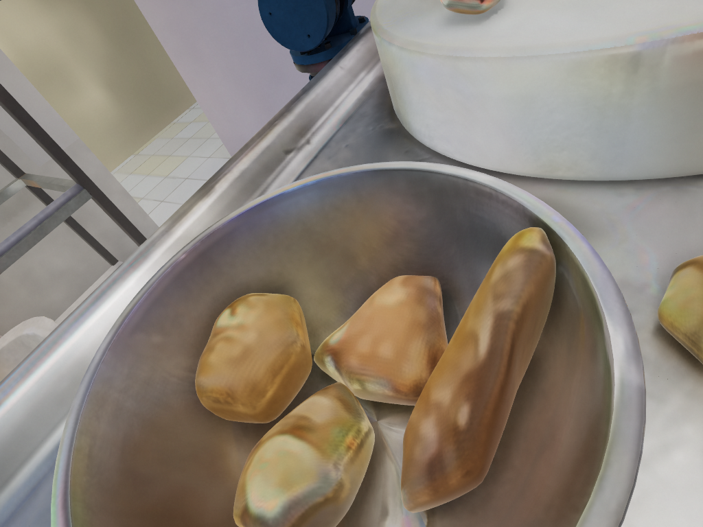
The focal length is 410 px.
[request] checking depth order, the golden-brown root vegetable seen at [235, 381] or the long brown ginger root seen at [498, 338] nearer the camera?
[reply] The long brown ginger root.
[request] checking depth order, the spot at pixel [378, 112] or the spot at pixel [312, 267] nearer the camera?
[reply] The spot at pixel [312, 267].
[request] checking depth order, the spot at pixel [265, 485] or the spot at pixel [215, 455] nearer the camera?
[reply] The spot at pixel [265, 485].
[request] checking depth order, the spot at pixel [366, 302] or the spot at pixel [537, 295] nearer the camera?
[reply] The spot at pixel [537, 295].
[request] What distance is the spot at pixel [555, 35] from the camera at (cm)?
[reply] About 20.5 cm.
